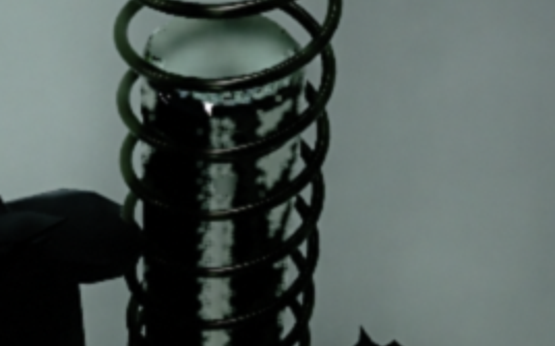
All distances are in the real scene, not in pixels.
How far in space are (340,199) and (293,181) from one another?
7.4cm

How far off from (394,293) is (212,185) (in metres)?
0.077

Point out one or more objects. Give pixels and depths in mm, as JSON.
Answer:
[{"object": "coil spring", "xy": [319, 98], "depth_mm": 106}]

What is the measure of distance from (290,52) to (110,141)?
86 millimetres

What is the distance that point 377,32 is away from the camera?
18.6 cm

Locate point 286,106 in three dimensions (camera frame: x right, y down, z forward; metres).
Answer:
(0.001, -0.005, 0.104)

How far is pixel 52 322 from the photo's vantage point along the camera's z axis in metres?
0.114

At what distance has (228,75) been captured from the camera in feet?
0.340

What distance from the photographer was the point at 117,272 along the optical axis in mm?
114

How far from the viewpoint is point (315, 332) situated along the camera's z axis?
18.0cm

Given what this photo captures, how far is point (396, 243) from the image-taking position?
0.181m

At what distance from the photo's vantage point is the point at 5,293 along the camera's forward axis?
10.5 cm

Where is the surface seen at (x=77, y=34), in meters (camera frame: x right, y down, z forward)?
(-0.026, -0.018, 0.192)

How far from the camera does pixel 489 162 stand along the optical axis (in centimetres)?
18.1
